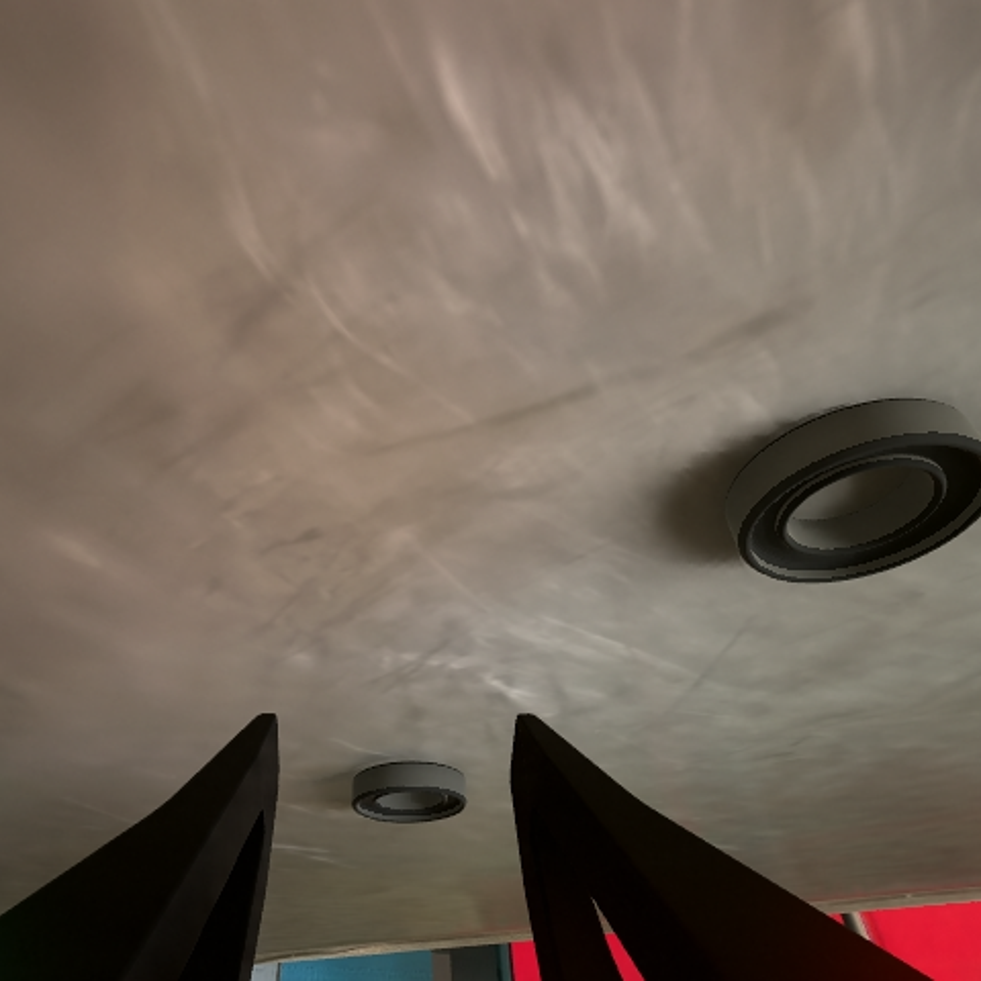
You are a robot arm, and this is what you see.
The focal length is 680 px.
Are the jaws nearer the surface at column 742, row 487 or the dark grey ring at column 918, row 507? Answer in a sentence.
My pick is the surface at column 742, row 487.
